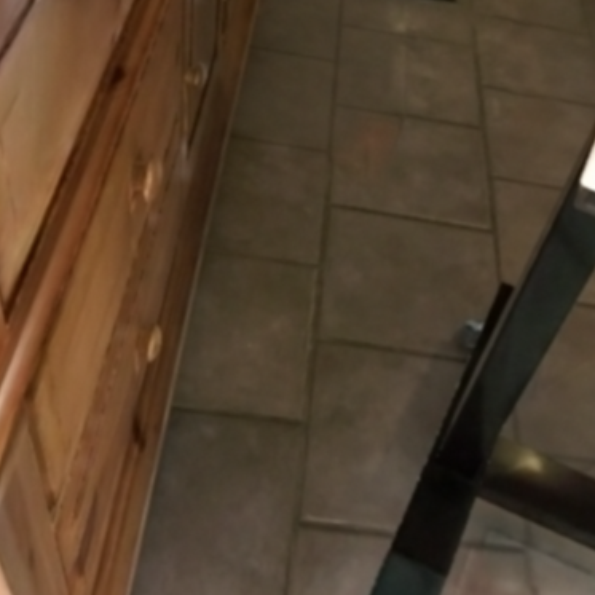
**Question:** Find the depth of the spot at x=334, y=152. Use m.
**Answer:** 1.56 m

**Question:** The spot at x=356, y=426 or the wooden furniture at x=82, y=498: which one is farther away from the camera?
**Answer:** the spot at x=356, y=426

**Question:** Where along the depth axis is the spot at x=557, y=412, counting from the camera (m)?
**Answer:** 1.21 m

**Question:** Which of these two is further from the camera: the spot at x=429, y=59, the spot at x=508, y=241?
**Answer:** the spot at x=429, y=59

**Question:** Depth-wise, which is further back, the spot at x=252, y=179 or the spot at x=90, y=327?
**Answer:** the spot at x=252, y=179

